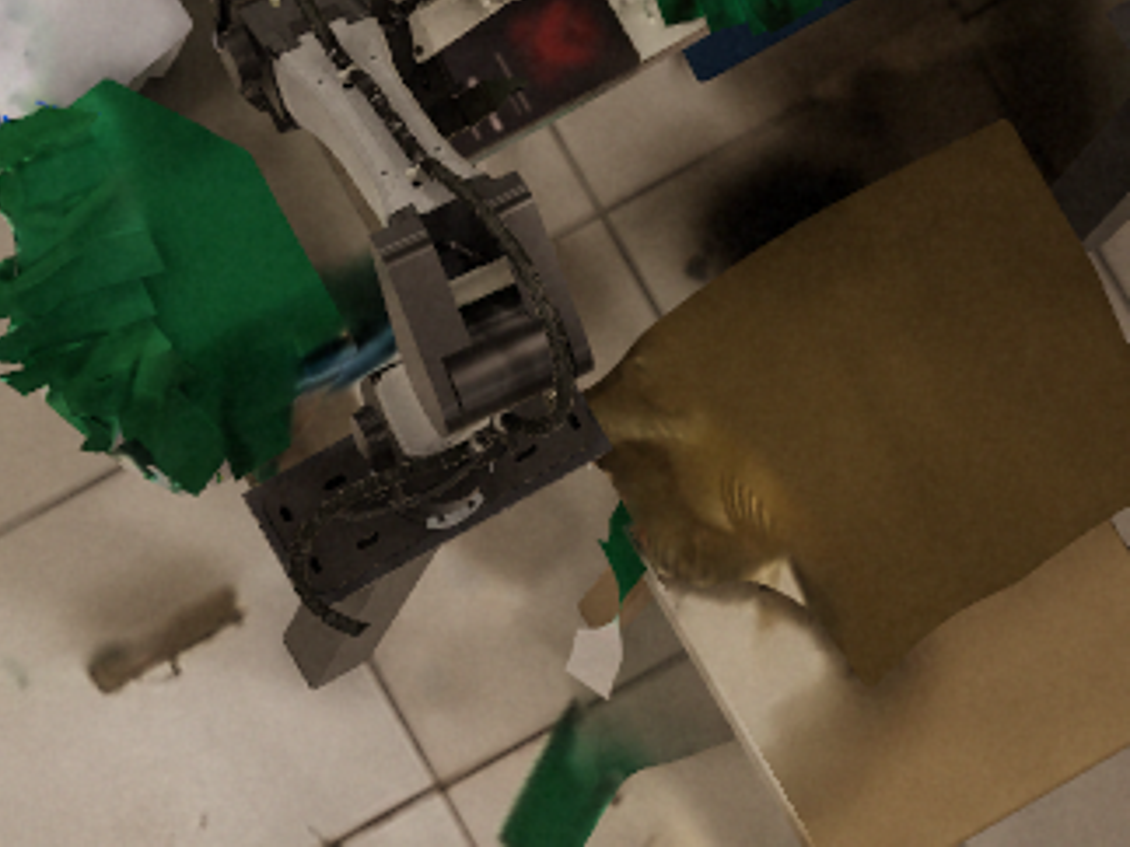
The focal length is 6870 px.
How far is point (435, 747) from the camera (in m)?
4.86
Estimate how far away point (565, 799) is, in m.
4.86
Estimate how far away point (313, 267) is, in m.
4.58
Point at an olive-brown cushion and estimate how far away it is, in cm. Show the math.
Location: (998, 397)
Endpoints: (657, 573), (1098, 279)
Size in the image = √((1098 - 657)² + (573 - 279)²) = 530 px
Real size ≈ 35.5 cm
Distance from the camera = focal length · real size / size in the image = 6870 · 35.5 / 530 = 460.2 cm
